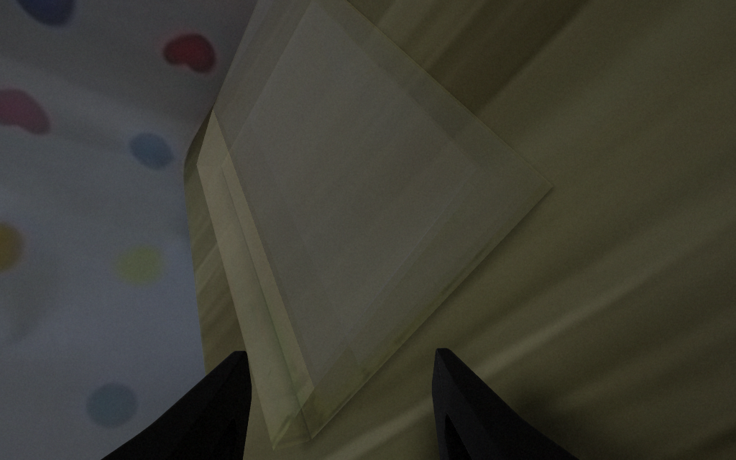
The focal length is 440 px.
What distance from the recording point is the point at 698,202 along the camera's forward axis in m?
0.109

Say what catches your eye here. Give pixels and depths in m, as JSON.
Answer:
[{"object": "translucent plastic sheet", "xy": [307, 90], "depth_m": 0.200}]

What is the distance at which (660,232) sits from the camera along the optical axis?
0.114 m

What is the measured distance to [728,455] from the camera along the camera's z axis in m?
0.096

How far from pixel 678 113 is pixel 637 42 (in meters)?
0.026

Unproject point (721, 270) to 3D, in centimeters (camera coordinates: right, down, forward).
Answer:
(8.3, 0.9, 10.3)

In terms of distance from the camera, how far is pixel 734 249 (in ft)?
0.336

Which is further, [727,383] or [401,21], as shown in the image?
[401,21]

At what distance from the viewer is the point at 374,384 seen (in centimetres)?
17.6

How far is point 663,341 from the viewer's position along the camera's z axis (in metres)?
0.109

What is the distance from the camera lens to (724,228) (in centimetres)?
10.5

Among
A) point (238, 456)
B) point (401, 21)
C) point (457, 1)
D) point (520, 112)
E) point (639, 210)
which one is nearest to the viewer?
point (238, 456)

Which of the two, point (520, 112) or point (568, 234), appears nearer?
point (568, 234)

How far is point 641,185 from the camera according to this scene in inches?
4.70

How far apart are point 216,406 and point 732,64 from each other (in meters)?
0.142

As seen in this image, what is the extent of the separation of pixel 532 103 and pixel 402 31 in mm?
86

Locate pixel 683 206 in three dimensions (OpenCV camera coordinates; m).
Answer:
(0.079, -0.006, 0.111)

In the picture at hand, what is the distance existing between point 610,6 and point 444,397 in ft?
0.413
